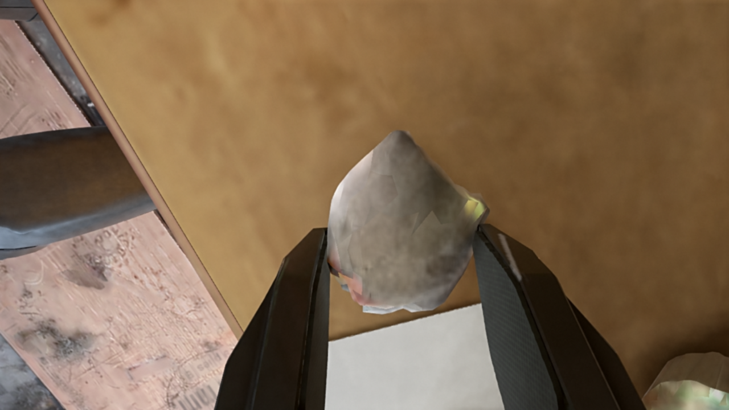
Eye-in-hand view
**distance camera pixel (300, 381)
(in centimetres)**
~6.1 cm

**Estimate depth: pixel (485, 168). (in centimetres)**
~17.4 cm

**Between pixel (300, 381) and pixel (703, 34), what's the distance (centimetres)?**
~20.4 cm

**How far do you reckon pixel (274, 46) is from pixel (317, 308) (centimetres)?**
~13.0 cm

